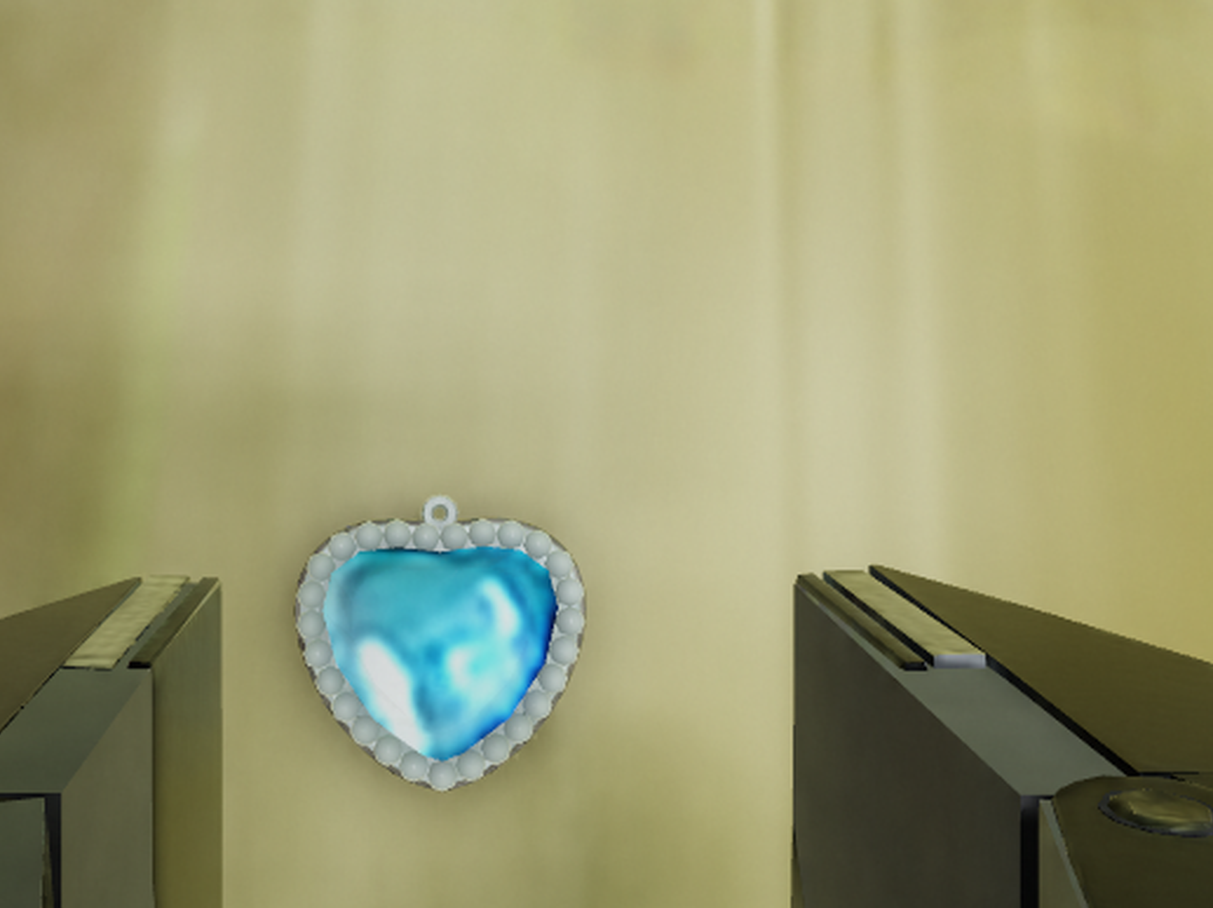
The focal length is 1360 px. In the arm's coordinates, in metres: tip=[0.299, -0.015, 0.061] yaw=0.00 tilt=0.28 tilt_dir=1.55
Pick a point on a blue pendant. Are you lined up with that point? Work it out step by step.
Blue pendant: pixel (414, 679)
Going straight down, the gripper lands at: (475, 727)
Error right in the picture: about -0.007 m
Error up in the picture: about 0.005 m
Picture right, in the arm's axes = (cos(yaw), sin(yaw)) = (cos(0.00), sin(0.00)) = (1.000, 0.000)
Picture up, in the arm's axes = (-sin(yaw), cos(yaw)) = (0.000, 1.000)
Move = error right * picture right + error up * picture up = -0.007 * (1.000, 0.000) + 0.005 * (0.000, 1.000) = (-0.007, 0.005) m
Goal = tip + move = (0.299, -0.015) + (-0.007, 0.005) = (0.292, -0.010) m
Distance to move = sqrt((-0.007)^2 + 0.005^2) = 0.009 m
Lined up (within 0.02 m)? 0.009 < 0.02, so yes
